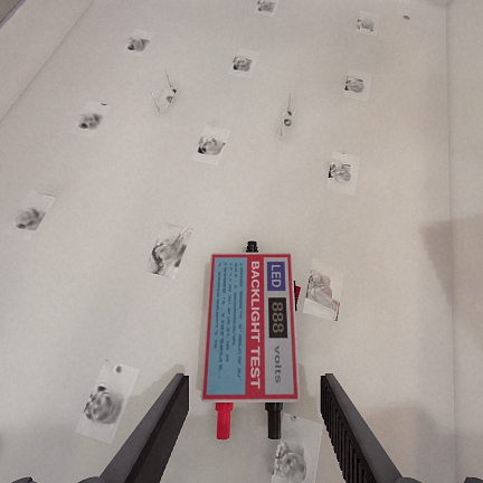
**Question:** State the up/down offset of the spot at pixel <247, 163> from the gripper's pointing line in the gripper's own frame. Answer in centimeters. Digits only. Positive means down.
**Answer:** -15.6

**Question:** How far ahead, along the approach direction, is the spot at pixel <247, 163> from the gripper fingers, in centimeters? Digits only.
**Answer:** 8.8

**Question:** Up or down in the image to point at the spot at pixel <38, 225>?
**Answer:** up

**Question:** sideways move needed to align with the spot at pixel <38, 225>, in centimeters? Digits only. Use signs: + is right.
**Answer:** -18.5

